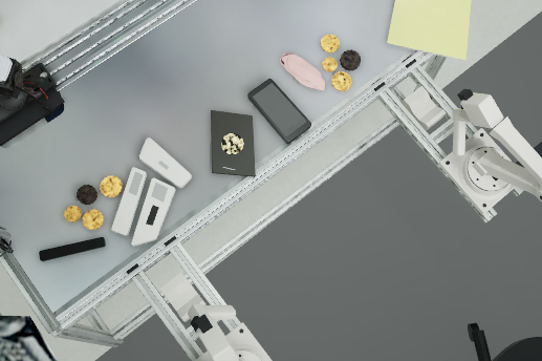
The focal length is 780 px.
1. For my lab report, what is the width of the dark booklet at (228, 135)? Give it in feet.
0.3 feet
2. Tell me the distance between the thick white block at (158, 156) and the dark booklet at (228, 135). Give it in feet.
0.5 feet
3. What is the longest dimension of the dark booklet at (228, 135)? Give it in feet.
0.5 feet
